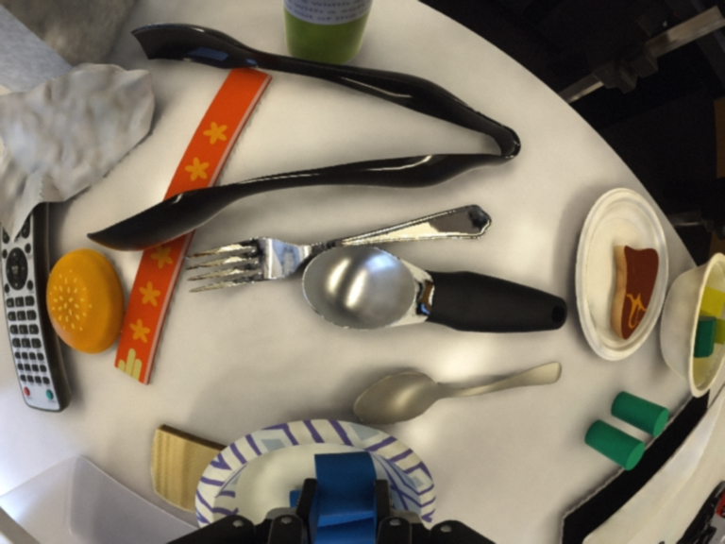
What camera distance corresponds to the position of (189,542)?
70 mm

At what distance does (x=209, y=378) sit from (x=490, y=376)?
190 millimetres

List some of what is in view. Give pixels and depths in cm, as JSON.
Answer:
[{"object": "white plate", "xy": [618, 210], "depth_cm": 21.4}, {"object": "brown toy food", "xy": [624, 303], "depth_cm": 21.0}, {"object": "crumpled white tissue", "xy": [76, 107], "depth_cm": 12.6}, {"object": "orange strip", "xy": [143, 305], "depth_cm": 16.9}, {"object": "remote control", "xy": [34, 331], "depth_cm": 13.7}, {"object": "silver fork", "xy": [274, 262], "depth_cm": 18.2}]

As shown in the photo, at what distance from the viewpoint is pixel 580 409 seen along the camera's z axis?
0.744 feet

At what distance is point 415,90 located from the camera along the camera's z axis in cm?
18.5

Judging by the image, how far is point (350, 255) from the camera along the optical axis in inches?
7.12

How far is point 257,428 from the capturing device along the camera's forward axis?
186 millimetres

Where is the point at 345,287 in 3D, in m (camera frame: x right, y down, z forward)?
(-0.010, 0.009, 0.185)

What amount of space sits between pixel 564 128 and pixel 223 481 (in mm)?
347

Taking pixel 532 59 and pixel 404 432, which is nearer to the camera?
pixel 404 432

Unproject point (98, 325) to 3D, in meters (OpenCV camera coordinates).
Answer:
(-0.163, 0.033, 0.152)

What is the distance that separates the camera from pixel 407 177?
168mm

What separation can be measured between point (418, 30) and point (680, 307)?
34.7cm

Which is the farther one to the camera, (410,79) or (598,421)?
(598,421)

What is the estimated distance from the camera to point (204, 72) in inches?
6.80

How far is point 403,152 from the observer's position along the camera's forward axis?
19.5 cm

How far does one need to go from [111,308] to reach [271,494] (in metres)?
0.163

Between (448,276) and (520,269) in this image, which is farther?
(520,269)
